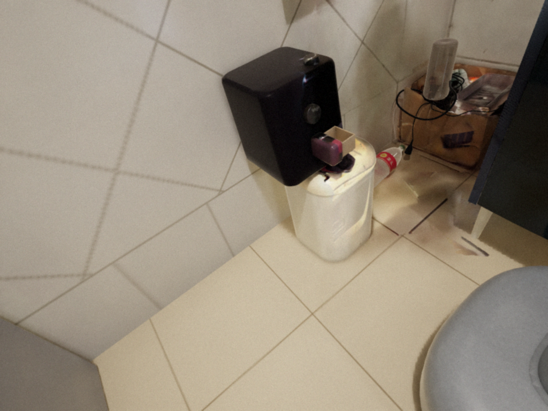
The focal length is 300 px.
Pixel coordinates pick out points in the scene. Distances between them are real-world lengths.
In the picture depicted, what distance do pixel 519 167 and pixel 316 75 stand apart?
571 millimetres

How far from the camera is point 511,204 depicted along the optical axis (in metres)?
0.824

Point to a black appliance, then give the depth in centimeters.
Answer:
[303,120], 74.9 centimeters

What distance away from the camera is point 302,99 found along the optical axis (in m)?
0.719

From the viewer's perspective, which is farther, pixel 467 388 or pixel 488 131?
pixel 488 131

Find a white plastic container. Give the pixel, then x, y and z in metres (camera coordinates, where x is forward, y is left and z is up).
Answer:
[321, 214], at (0.949, -0.154, -0.028)

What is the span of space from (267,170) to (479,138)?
0.944 m

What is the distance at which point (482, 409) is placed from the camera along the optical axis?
55.1 cm

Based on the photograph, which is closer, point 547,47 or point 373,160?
point 547,47

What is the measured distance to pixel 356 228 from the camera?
1.060 meters

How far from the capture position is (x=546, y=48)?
0.594 m

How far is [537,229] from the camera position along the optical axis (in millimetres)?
803

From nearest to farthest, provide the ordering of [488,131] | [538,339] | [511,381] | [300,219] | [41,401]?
[511,381] < [538,339] < [41,401] < [300,219] < [488,131]

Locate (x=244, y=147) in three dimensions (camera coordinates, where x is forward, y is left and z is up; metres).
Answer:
(0.930, 0.093, 0.181)

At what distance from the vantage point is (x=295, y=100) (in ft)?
2.321

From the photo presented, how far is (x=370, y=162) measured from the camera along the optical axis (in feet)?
2.968

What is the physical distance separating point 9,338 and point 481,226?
1432 mm

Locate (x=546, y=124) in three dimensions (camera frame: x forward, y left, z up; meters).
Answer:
(0.661, -0.608, 0.180)

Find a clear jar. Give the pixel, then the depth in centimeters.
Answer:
(440,72), 124.0 centimeters

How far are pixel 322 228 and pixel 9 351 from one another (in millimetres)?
890
